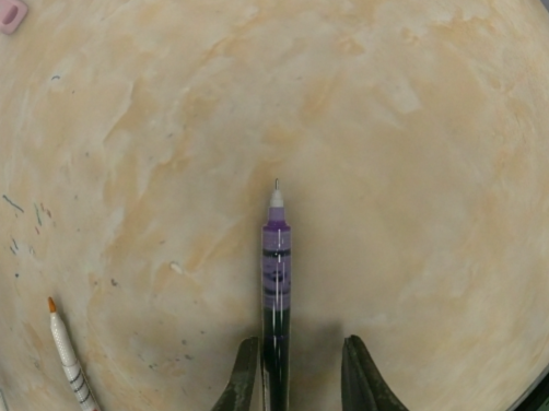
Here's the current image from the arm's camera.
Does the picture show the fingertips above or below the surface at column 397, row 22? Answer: Below
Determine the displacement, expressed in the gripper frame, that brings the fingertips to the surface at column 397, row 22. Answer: 4.0 centimetres right, then 13.3 centimetres up, then 3.0 centimetres forward
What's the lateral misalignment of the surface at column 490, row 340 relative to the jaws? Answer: 10.7 centimetres right
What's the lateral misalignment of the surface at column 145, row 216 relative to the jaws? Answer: 5.6 centimetres left
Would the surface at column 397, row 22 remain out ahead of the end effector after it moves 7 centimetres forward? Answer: No
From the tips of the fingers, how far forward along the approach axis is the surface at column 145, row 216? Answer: 1.3 centimetres
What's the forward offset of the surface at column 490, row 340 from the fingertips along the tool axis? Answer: 0.8 centimetres
